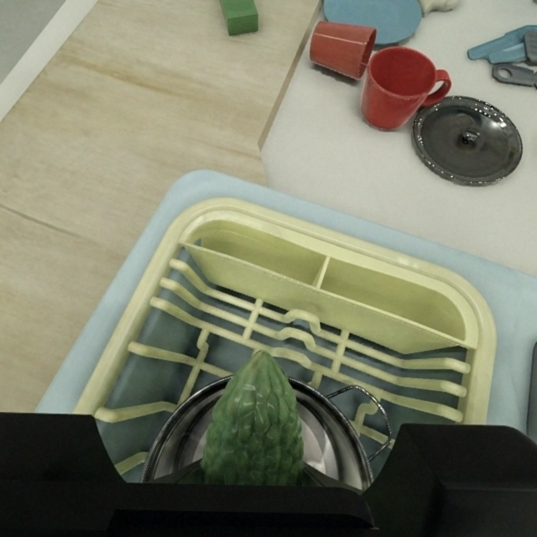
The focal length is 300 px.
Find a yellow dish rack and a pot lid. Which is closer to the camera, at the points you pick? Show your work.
Yellow dish rack: pixel (338, 289), depth ≈ 15.9 cm
Pot lid: pixel (462, 122), depth ≈ 28.4 cm
Depths: 15.9 < 28.4
Closer: yellow dish rack
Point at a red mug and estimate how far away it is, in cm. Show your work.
Position in the image: (405, 79)
Edges: (377, 52), (416, 110)
Size in pixels = √((416 - 377)² + (110 - 52)²) = 70 px
Physical size ≈ 5.9 cm
Distance from the camera = focal length · physical size / size in pixels = 300 · 5.9 / 70 = 25.3 cm
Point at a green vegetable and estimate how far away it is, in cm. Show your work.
Position in the image: (252, 444)
Edges: (212, 416), (300, 418)
Size in pixels = √((300 - 212)² + (418 - 416)²) = 88 px
Physical size ≈ 3.3 cm
Distance from the camera = focal length · physical size / size in pixels = 300 · 3.3 / 88 = 11.2 cm
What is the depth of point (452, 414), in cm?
11.3
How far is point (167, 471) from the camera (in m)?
0.15
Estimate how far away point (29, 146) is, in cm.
25.9
